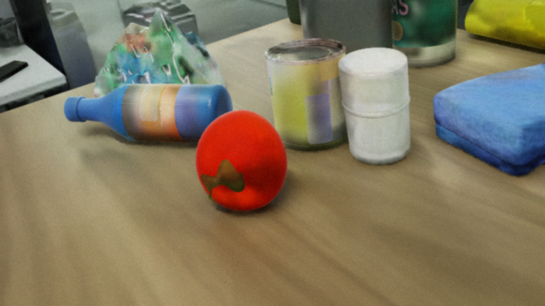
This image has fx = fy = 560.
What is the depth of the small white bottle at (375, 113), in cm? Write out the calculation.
True size ≈ 6.3 cm
Edge pixels: (371, 48), (379, 164)
Apparent size = √((379 − 371)² + (164 − 48)²) = 116 px
Distance = focal length × true size / apparent size = 560 × 6.3 / 116 = 30.4 cm
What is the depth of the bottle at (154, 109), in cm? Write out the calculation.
True size ≈ 3.7 cm
Edge pixels: (154, 141), (155, 83)
Apparent size = √((155 − 154)² + (141 − 83)²) = 58 px
Distance = focal length × true size / apparent size = 560 × 3.7 / 58 = 35.7 cm
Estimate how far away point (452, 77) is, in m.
0.393
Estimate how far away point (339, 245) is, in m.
0.250
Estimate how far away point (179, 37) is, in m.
0.416
